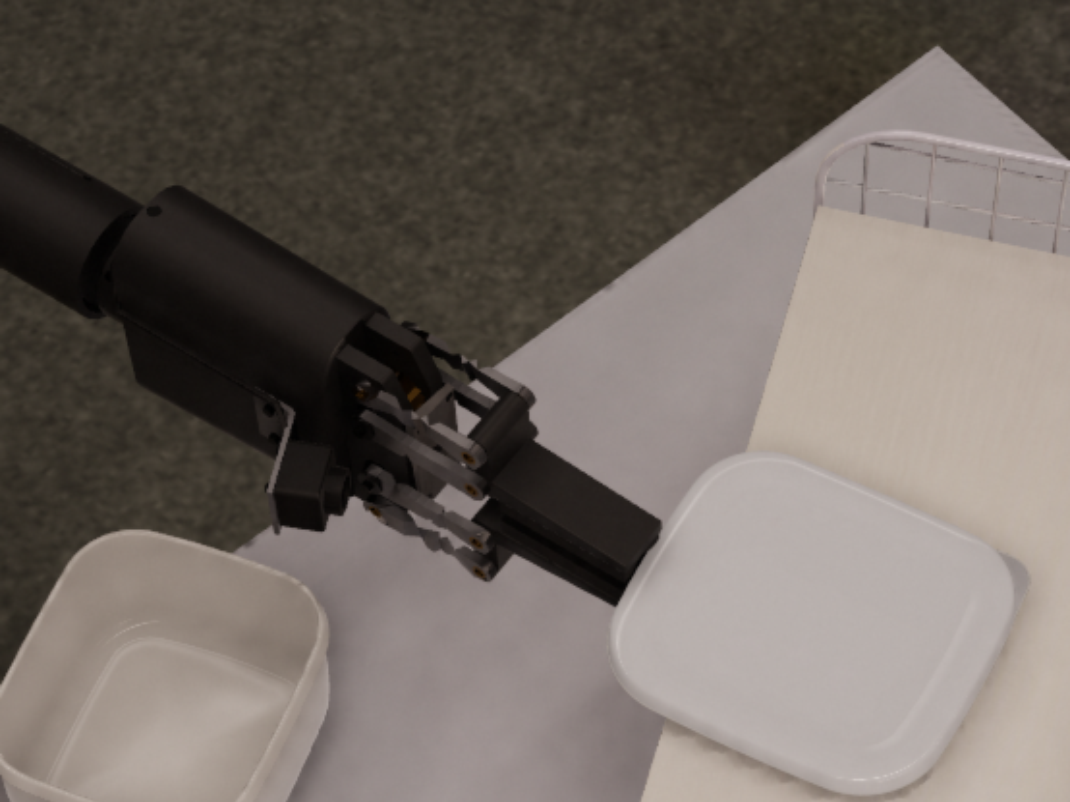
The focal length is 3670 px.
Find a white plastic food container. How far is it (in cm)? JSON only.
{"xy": [180, 748], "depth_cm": 148.4}
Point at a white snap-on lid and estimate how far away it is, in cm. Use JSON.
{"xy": [816, 629], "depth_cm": 126.8}
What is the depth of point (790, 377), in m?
1.34
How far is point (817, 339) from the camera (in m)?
1.35
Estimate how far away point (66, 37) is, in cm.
250.8
